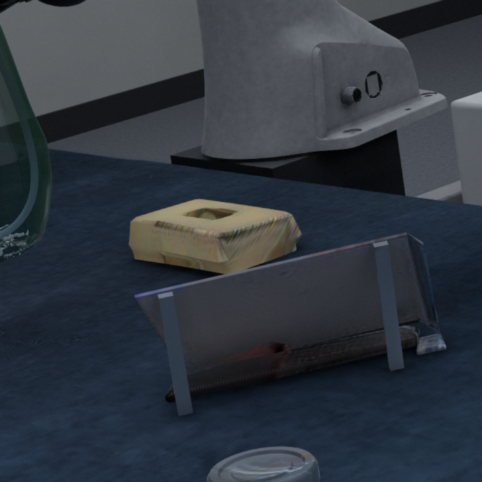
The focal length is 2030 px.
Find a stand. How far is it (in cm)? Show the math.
Location: (334, 303)
Edges: (167, 354), (432, 293)
Apparent size = sqrt((432 - 167)^2 + (354 - 293)^2) = 272 px
Physical size: about 15.7 cm
Depth = focal length * physical size / apparent size = 2030 * 15.7 / 272 = 117.2 cm
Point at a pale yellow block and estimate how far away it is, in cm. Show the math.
Location: (206, 234)
Edges: (130, 224), (296, 248)
Apparent size = sqrt((296 - 130)^2 + (248 - 224)^2) = 168 px
Physical size: about 12.1 cm
Depth = focal length * physical size / apparent size = 2030 * 12.1 / 168 = 146.2 cm
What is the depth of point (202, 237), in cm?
136.6
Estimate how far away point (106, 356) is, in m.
1.230
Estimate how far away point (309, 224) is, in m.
1.463
